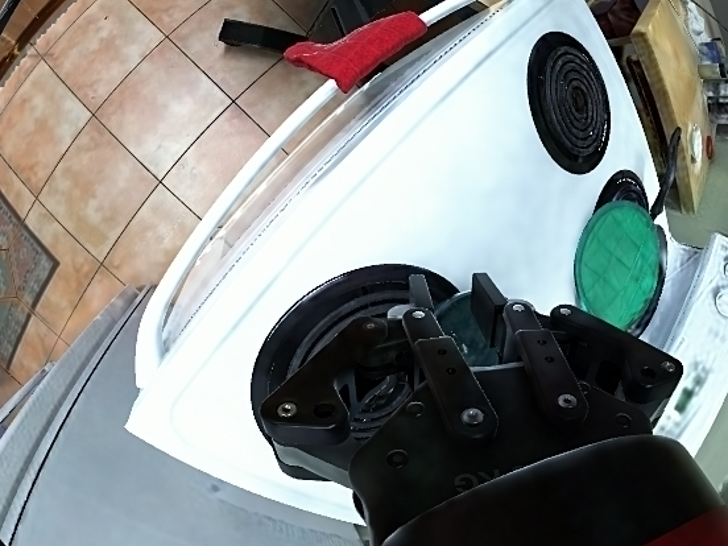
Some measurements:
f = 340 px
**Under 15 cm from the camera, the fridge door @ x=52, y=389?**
No.

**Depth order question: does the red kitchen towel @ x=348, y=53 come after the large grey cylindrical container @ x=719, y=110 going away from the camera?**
No.

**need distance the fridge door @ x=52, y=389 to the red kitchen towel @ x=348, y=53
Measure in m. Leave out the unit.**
0.645

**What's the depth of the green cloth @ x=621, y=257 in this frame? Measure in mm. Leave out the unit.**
387

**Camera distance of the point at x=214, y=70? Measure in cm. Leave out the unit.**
92.1

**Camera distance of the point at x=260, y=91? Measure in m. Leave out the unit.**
0.998

